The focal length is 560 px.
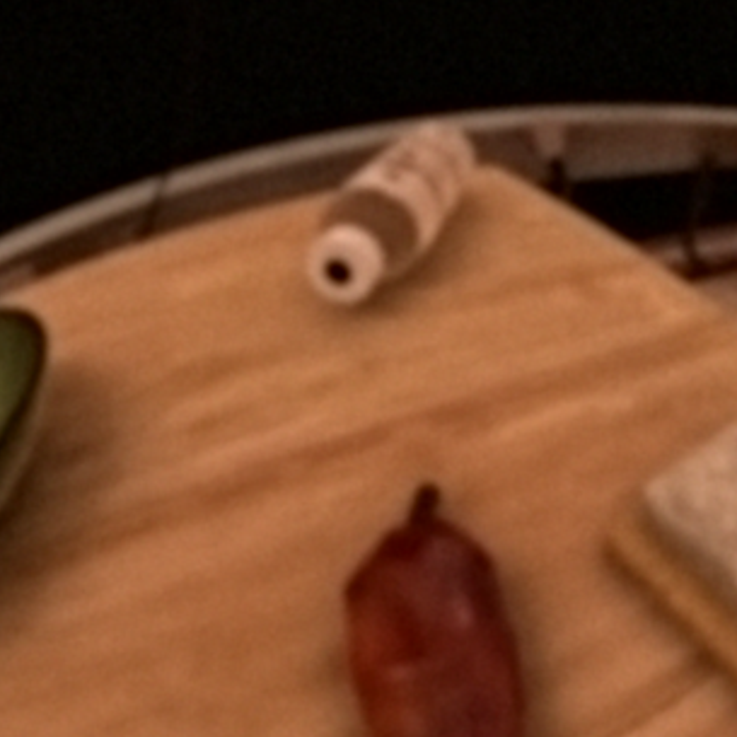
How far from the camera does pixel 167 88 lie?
0.709 meters

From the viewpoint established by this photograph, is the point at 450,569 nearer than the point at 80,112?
Yes

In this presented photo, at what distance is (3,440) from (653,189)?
1331 mm

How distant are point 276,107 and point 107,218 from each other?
0.303 metres

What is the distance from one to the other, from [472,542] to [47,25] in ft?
2.699

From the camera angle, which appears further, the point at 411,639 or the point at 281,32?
the point at 281,32

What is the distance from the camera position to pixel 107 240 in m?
0.665

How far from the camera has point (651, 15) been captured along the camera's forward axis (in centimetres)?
89.0

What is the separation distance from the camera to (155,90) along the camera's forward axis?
0.703 meters

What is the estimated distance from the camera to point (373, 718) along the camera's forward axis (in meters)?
0.124

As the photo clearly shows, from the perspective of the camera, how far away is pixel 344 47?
770 mm

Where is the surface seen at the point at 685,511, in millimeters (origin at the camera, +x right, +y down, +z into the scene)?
(99, 43, 153)

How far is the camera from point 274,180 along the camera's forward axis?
2.351 feet

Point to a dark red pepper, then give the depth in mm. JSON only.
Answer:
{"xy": [428, 697], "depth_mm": 118}

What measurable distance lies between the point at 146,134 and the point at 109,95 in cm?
8.2

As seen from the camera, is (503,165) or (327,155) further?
(503,165)

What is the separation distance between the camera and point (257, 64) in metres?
0.739

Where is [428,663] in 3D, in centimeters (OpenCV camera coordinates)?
(1.3, 7.1, 12.3)
